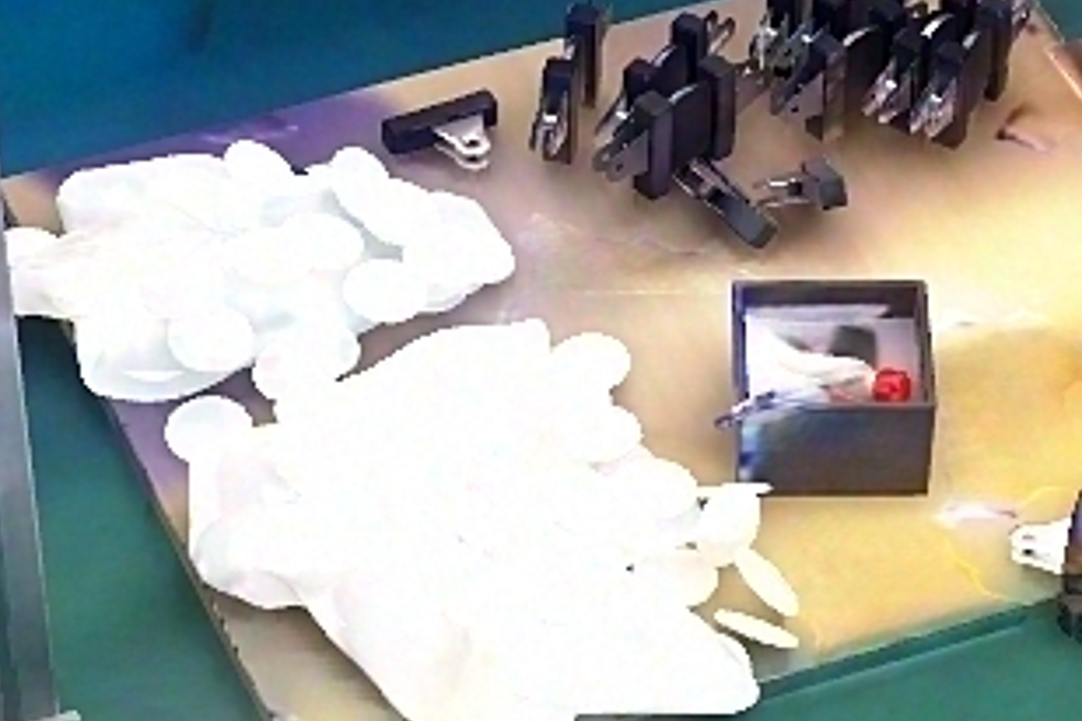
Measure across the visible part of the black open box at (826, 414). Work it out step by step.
True span ~ 10.9 cm
Endpoints: (826, 280), (826, 497)
Span in the image = 497 - 280 = 217 px
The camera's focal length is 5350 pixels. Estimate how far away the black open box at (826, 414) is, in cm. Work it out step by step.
Distance = focal length * true span / span in the image = 5350 * 10.9 / 217 = 268.7 cm
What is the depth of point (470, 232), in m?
2.712
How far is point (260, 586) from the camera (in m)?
2.520
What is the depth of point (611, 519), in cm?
255.9
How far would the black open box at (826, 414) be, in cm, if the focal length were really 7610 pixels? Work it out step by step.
Distance = focal length * true span / span in the image = 7610 * 10.9 / 217 = 382.3 cm
